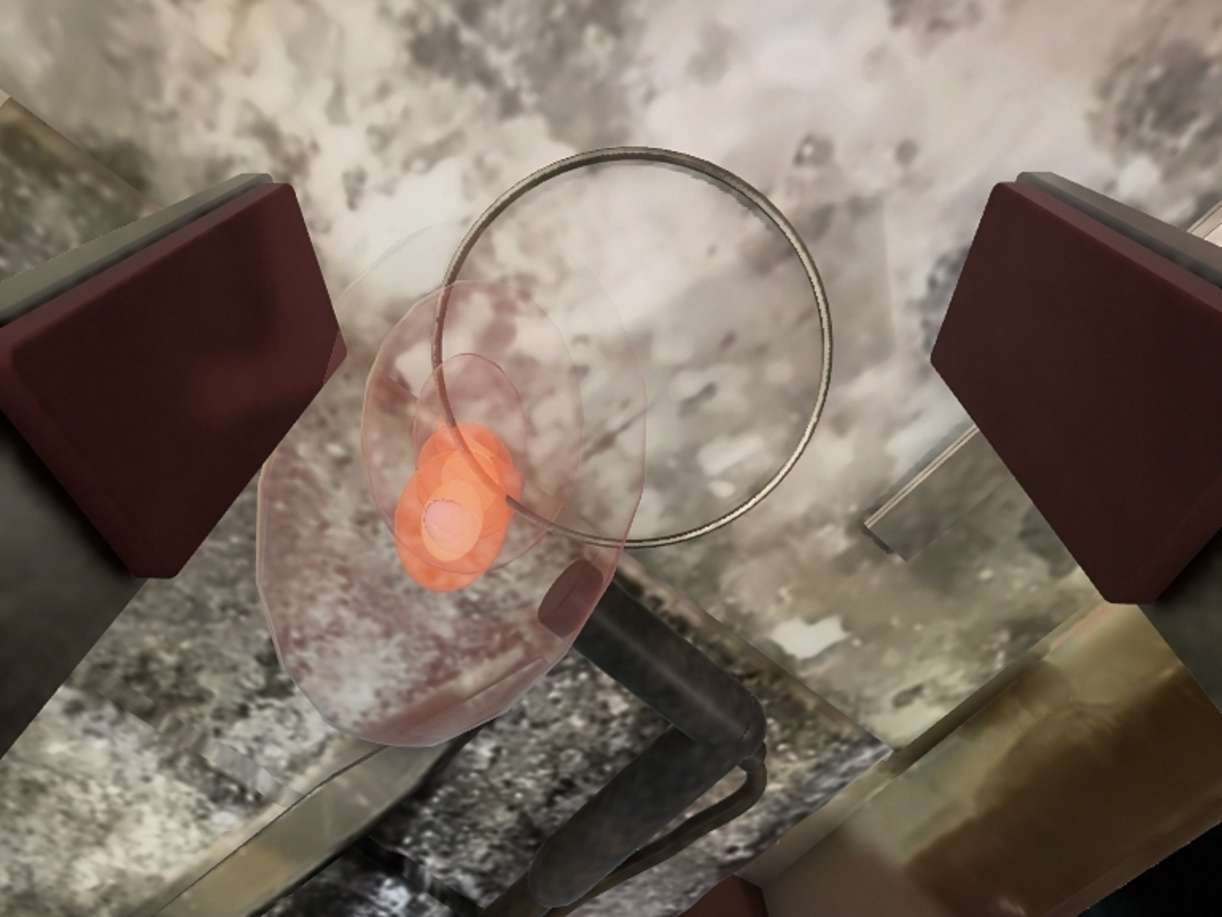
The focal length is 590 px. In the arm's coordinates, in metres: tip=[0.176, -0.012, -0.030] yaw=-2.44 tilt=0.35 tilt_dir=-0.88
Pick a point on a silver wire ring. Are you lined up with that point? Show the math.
Silver wire ring: pixel (745, 188)
Spot straight below the gripper: (634, 273)
Offset right in the image ≈ 0.016 m
Offset up in the image ≈ 0.011 m
Image right, in the arm's axes = (cos(yaw), sin(yaw)) = (cos(-2.44), sin(-2.44)) = (-0.764, -0.645)
Image up, in the arm's axes = (-sin(yaw), cos(yaw)) = (0.645, -0.764)
Move = offset right × image right + offset up × image up = 0.016 × (-0.764, -0.645) + 0.011 × (0.645, -0.764) = (-0.005, -0.019) m
New position = tip + move = (0.176, -0.012) + (-0.005, -0.019) = (0.171, -0.031) m
Length of the move = √((-0.005)² + (-0.019)²) = 0.01965 m
Lined up (within 0.02 m)? 0.01965 < 0.02, so yes
